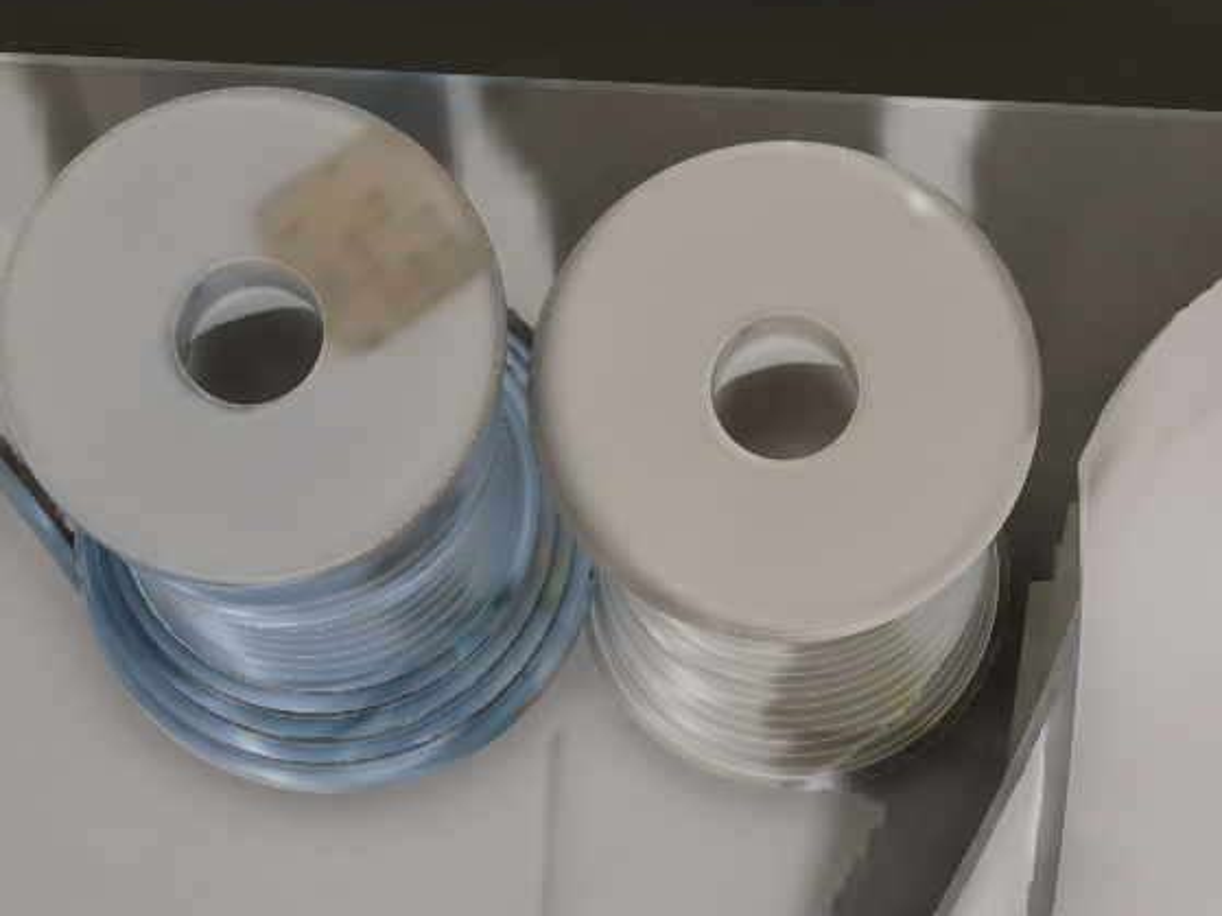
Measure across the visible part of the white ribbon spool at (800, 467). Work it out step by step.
Physical size ≈ 5.1 cm
Edges: (529, 420), (1014, 504)
Size in the image = √((1014 - 529)² + (504 - 420)²) = 492 px
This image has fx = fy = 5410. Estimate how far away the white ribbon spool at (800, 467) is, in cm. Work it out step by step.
Distance = focal length · physical size / size in the image = 5410 · 5.1 / 492 = 56.1 cm
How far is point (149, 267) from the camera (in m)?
0.57
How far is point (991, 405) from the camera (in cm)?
56.5
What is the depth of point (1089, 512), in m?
0.58
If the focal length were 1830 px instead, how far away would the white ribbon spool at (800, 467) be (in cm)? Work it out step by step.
Distance = focal length · physical size / size in the image = 1830 · 5.1 / 492 = 19.0 cm
